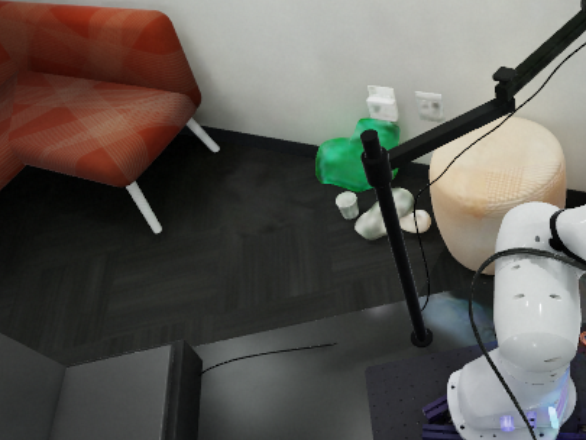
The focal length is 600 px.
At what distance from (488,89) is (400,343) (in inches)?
48.77

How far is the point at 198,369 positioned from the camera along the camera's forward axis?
130.8 cm

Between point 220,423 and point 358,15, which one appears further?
point 358,15

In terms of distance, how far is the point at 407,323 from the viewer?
1.247m

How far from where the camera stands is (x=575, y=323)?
70.5 centimetres

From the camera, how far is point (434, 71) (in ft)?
7.168

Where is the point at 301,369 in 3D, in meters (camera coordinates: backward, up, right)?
(-1.251, -0.315, 0.019)

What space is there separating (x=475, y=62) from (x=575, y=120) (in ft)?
1.301

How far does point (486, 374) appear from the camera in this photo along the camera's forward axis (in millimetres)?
968

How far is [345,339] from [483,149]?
106.0 cm

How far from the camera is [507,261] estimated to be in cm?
77.9

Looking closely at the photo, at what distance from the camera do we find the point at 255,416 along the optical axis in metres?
1.210

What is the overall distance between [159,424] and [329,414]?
32.0cm

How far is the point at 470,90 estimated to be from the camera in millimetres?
2156

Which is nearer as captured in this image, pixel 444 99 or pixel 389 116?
pixel 444 99

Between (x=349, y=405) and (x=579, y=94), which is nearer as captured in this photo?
(x=349, y=405)

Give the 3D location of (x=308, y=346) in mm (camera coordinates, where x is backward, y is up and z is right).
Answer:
(-1285, -273, 35)
